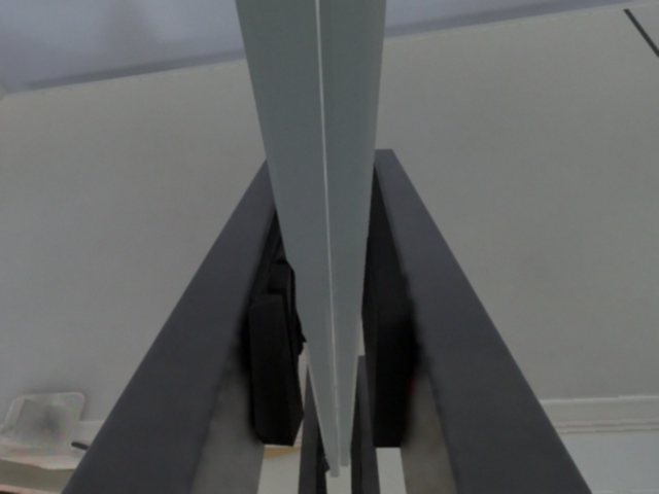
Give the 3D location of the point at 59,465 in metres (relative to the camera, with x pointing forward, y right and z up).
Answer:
(0.307, -0.189, -0.153)

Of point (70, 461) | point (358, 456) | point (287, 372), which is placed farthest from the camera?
point (70, 461)

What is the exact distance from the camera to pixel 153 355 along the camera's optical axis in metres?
0.03

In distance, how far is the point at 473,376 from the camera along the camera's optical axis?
0.103 ft

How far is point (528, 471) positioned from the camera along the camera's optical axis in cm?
2.5

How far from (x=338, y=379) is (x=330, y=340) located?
0.108 feet

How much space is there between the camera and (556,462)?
0.083ft

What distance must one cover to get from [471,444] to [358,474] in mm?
139

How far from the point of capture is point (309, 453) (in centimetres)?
15.2

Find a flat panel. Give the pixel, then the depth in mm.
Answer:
(295,103), 30 mm

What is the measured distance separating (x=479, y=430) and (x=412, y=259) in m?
0.02

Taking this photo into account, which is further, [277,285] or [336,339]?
[336,339]

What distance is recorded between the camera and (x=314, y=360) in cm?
7.2

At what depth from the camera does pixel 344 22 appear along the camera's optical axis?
1.18 inches

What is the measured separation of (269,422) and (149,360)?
0.02 meters

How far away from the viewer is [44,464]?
0.992ft

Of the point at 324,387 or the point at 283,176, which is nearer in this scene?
the point at 283,176

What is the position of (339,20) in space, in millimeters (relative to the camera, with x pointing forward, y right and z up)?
(30, 1, 16)
